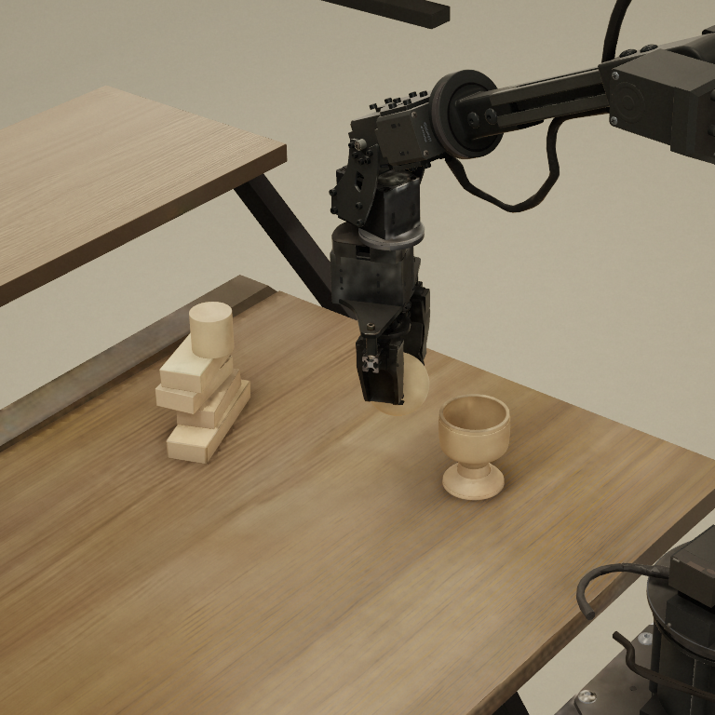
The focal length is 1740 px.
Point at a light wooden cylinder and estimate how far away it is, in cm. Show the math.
Pixel: (215, 327)
Opposite edges: (209, 301), (213, 358)
Apparent span = sqrt((213 - 209)**2 + (358 - 301)**2) = 57 px
Actual span ~ 4.0 cm
Distance = focal length * actual span / apparent span = 1740 * 4.0 / 57 = 122.1 cm
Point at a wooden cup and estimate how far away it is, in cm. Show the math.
Pixel: (482, 433)
Opposite edges: (474, 394), (474, 499)
Apparent span = 499 - 394 = 105 px
Actual span ~ 7.1 cm
Distance = focal length * actual span / apparent span = 1740 * 7.1 / 105 = 117.7 cm
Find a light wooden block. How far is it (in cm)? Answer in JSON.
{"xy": [163, 398], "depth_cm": 120.6}
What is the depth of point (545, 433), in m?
1.224
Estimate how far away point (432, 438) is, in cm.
122.2
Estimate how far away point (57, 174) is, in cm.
129.6
